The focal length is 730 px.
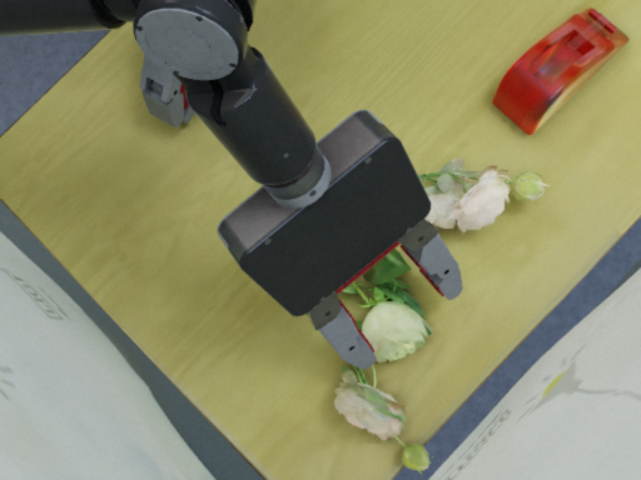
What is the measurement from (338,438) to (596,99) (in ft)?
1.519

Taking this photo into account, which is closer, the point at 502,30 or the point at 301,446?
the point at 301,446

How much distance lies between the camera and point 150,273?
824 mm

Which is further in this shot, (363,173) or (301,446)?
(301,446)

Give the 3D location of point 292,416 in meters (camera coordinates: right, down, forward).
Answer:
(-0.030, 0.188, 0.775)

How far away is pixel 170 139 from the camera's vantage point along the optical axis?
0.853 meters

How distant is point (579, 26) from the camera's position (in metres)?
0.780

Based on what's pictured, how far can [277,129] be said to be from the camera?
435mm

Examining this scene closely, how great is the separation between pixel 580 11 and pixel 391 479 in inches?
21.26

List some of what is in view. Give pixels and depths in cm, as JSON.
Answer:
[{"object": "red tape dispenser", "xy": [547, 91], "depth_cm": 74.2}, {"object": "cream rose", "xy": [386, 331], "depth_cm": 72.1}, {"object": "pink peony spray", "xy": [452, 194], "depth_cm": 76.0}]

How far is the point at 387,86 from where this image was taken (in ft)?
2.740

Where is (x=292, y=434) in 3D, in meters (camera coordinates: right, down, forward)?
(-0.030, 0.205, 0.771)

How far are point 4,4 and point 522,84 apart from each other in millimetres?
509

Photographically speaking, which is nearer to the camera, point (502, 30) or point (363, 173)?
point (363, 173)

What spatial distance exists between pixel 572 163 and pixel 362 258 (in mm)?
334

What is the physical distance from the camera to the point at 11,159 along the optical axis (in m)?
0.871

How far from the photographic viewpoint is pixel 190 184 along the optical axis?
83.9 centimetres

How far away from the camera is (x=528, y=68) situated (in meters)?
0.753
